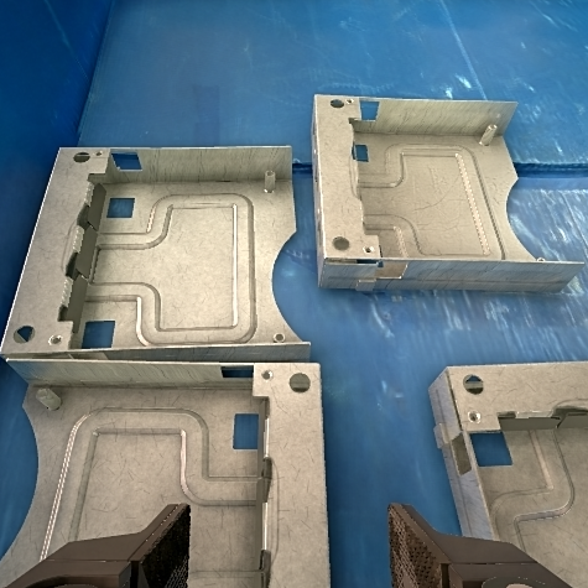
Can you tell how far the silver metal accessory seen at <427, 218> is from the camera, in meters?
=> 0.234
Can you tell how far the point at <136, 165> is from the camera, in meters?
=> 0.254
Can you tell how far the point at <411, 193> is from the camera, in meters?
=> 0.244
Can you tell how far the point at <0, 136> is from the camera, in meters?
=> 0.196
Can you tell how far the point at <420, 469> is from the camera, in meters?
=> 0.163
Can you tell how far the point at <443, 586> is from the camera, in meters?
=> 0.069
